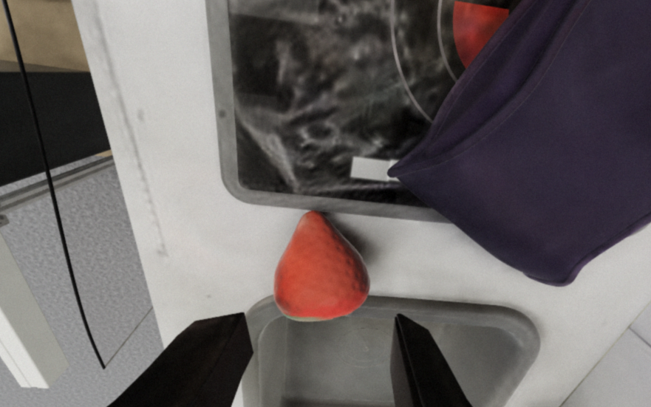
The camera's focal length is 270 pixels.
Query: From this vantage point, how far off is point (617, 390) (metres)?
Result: 0.147 m
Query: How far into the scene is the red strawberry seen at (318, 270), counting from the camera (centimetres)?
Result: 9.7 cm
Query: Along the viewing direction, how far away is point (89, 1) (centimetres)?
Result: 9.5 cm
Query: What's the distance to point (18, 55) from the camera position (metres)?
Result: 0.085 m
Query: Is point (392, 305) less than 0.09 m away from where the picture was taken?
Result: Nope
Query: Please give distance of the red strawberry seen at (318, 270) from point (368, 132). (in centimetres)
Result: 5.4 cm
